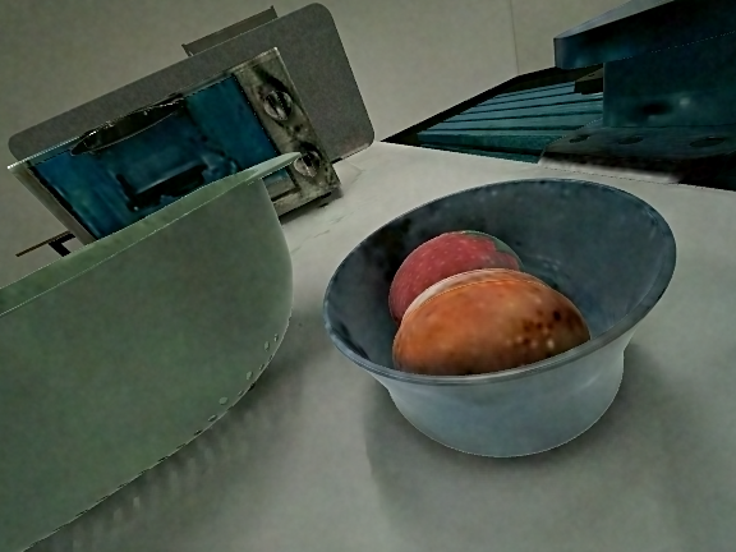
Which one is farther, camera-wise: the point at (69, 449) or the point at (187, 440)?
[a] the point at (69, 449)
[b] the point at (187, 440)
b
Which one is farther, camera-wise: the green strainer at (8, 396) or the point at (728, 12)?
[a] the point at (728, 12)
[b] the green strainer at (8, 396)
a
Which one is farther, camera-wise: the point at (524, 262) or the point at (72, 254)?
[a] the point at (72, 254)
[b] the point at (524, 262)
a
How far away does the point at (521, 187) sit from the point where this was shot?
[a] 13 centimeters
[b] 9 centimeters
a
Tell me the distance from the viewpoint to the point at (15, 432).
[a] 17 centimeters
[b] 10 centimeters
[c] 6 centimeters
b
